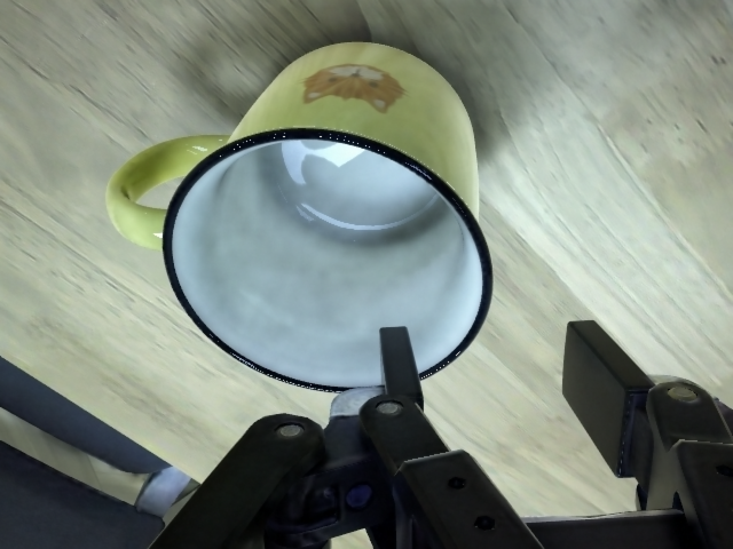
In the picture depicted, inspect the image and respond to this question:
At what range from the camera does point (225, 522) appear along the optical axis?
0.313 feet

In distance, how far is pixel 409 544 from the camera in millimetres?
101

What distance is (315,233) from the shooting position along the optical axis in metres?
0.270

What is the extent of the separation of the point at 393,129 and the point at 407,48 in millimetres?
68

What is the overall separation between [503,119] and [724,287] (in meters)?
0.122

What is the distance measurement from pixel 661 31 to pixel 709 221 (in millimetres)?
81

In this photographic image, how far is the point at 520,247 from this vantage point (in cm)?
27.9

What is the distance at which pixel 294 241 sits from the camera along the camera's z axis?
26.0cm

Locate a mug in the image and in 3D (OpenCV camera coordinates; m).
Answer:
[376, 156], at (0.004, -0.044, 0.248)

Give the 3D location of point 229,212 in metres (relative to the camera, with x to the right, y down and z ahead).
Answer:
(-0.046, -0.021, 0.225)

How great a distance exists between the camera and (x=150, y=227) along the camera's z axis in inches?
7.95

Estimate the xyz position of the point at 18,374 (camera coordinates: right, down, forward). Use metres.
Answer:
(-0.403, 0.116, 0.769)

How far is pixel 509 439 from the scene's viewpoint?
0.358 metres

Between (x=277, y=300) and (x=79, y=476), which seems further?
(x=79, y=476)

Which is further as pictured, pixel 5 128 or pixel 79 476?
pixel 79 476

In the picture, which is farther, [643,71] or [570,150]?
[570,150]

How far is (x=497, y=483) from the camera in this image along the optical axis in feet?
1.258

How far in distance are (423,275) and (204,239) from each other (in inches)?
3.16
